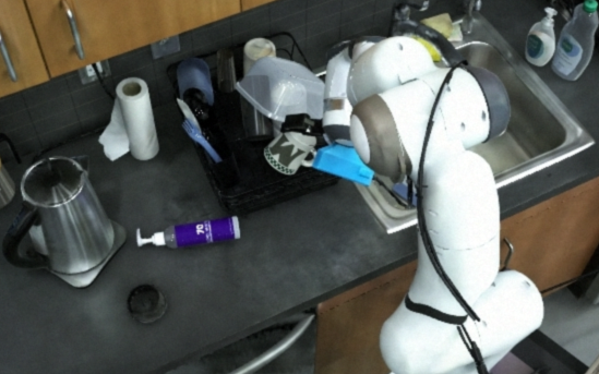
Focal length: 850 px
A string stretched from the dish soap bottle located at column 578, row 57 to the cutlery holder located at column 225, row 175 would measure 0.88 m.
Relative to the camera, the silver electric kettle located at column 55, row 201 sits at a depth of 1.55 m.
Along the camera's viewing axis, the dish soap bottle located at column 578, row 57 is 1.98 m out.
The purple bottle located at column 208, row 231 lies at roughly 1.75 m from the camera.
The depth of the surface at column 506, row 151 exceeds that of the cutlery holder located at column 225, row 175 by 0.33 m.
Given the surface at column 457, row 86 and the surface at column 67, row 17, the farther one from the lens is the surface at column 67, row 17.
The image puts the hand soap bottle located at column 537, row 44 at a depth of 2.03 m.
From the camera, the surface at column 322, row 194 is more distant than the surface at column 464, row 276 by 0.73 m.
